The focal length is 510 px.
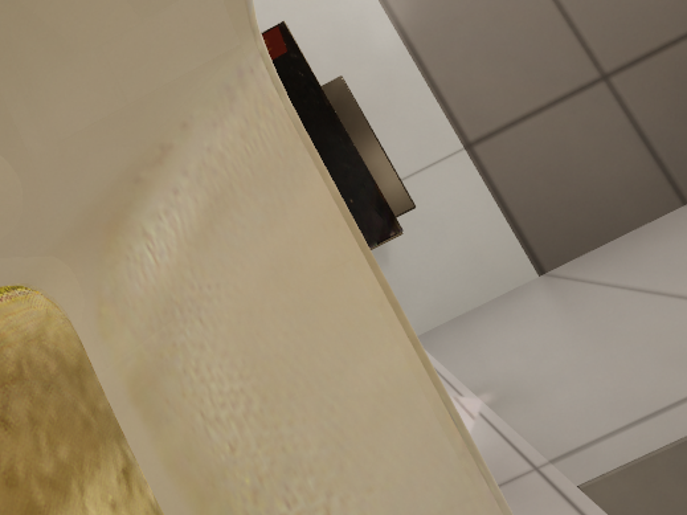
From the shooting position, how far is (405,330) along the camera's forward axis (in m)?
0.177

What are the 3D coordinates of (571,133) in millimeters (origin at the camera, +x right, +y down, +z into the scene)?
(443, -274, 1168)

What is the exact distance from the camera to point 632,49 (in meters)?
1.172

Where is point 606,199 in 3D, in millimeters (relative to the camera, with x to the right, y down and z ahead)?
(503, -137, 1182)

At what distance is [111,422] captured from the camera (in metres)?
0.154

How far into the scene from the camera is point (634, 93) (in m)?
1.177

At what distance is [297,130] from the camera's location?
167 millimetres

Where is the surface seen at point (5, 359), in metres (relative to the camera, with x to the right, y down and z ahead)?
(-0.085, 0.025, 0.116)

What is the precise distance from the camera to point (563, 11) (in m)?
1.154

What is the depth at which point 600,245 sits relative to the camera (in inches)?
46.64

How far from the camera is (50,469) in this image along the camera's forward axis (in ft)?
0.381

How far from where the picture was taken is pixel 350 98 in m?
0.953
